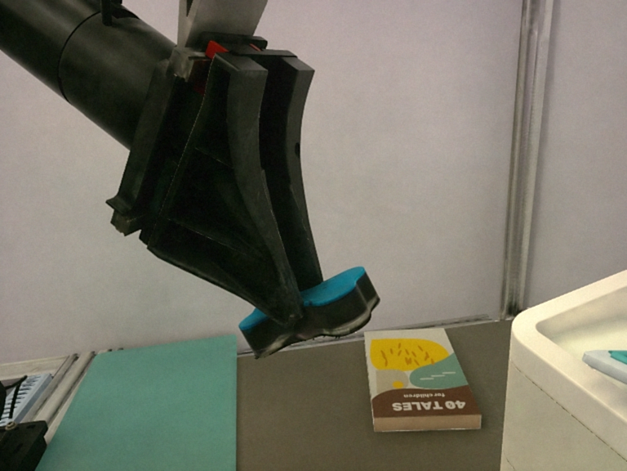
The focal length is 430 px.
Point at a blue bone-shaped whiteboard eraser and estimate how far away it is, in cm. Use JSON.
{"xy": [355, 299], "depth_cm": 19.6}
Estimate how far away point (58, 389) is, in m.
0.66
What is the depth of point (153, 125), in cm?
17.5
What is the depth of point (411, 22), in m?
0.64
